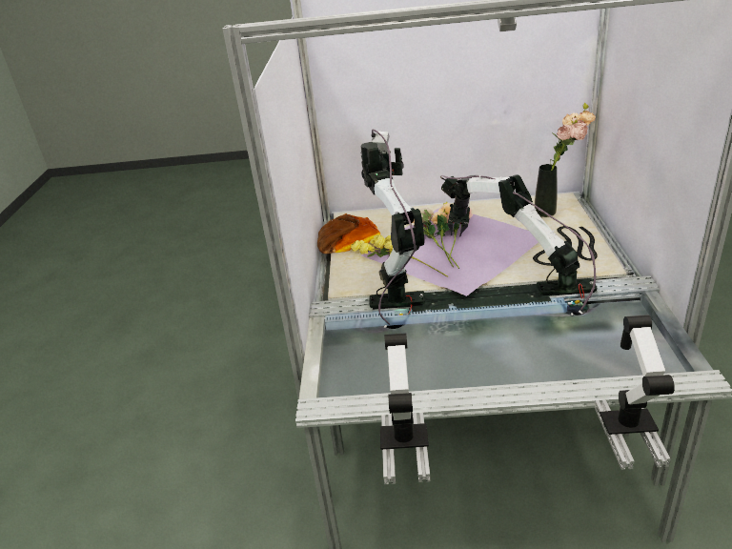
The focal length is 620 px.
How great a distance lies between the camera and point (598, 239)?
2.494 metres

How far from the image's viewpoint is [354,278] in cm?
241.6

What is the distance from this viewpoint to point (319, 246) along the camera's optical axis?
2.619 m

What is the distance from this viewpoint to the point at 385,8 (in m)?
2.465

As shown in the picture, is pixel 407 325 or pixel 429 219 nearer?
pixel 407 325

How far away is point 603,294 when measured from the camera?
218.9cm

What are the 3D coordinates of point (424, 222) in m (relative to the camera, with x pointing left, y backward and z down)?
(-0.250, -2.655, -0.222)

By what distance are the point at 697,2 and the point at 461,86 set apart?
1011mm

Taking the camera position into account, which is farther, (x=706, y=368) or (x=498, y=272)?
(x=498, y=272)

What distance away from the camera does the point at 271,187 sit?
5.734ft

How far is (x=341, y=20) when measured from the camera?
1.488 metres

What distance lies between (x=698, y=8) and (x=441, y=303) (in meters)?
1.186

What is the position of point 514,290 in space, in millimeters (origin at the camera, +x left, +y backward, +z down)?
(-537, -2252, 57)

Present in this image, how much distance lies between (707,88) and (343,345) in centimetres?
135.2

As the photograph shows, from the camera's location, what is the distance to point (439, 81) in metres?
2.619

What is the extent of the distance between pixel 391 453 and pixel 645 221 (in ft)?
4.274

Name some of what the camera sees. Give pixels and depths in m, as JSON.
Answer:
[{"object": "pink peony spray", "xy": [565, 132], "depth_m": 2.413}]

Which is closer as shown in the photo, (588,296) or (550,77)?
(588,296)
